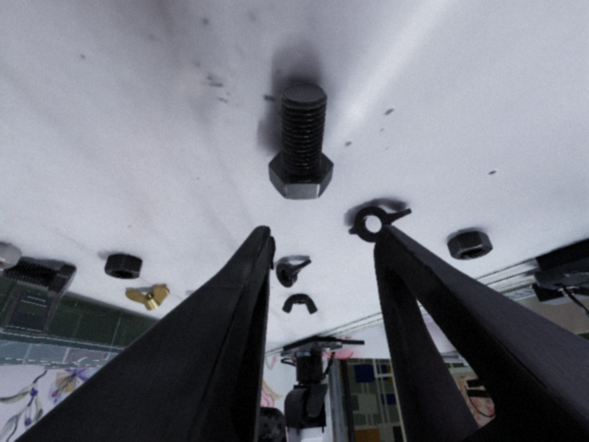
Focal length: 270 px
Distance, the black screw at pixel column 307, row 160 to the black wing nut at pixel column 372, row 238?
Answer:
75 millimetres.
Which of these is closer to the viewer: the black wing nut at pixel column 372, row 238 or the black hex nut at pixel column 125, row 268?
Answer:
The black wing nut.
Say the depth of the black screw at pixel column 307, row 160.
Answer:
104 millimetres.
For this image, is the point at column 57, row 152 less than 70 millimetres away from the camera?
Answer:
No.
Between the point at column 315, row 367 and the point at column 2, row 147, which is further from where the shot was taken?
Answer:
The point at column 315, row 367.
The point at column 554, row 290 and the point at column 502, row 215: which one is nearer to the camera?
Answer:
The point at column 502, row 215.
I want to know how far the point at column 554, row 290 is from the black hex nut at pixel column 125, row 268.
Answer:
370 millimetres.
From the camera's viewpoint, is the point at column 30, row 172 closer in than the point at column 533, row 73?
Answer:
No.
